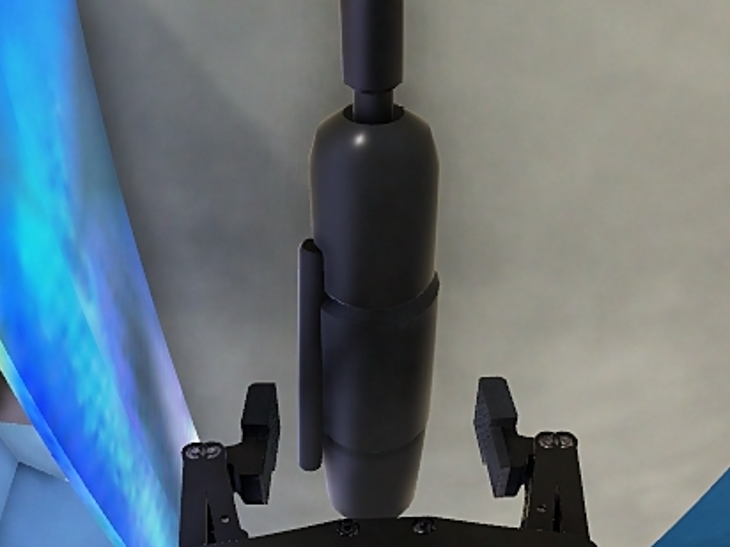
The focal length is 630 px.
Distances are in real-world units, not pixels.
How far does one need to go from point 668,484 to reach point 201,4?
0.998 ft

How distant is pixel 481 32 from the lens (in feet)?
0.46

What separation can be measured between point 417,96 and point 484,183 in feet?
0.11

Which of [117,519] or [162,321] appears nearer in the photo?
[117,519]

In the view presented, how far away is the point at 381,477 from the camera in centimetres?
19.7

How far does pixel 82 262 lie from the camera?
12.8 centimetres

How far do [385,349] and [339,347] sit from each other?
0.48 inches

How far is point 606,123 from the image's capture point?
0.511ft

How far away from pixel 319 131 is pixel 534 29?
5.8cm

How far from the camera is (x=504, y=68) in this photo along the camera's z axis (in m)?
0.14

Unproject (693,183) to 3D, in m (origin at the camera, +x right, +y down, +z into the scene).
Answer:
(0.099, -0.025, 0.170)

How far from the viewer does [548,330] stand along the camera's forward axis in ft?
0.67

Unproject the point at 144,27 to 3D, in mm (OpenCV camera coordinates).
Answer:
(-52, -58, 133)

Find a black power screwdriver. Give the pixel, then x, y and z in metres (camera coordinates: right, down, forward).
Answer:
(376,177), at (0.002, -0.020, 0.131)

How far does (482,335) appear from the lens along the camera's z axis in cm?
20.5

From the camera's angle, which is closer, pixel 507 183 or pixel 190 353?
pixel 507 183

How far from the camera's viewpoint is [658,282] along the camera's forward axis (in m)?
0.19

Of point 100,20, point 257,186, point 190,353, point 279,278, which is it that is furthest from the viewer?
point 190,353
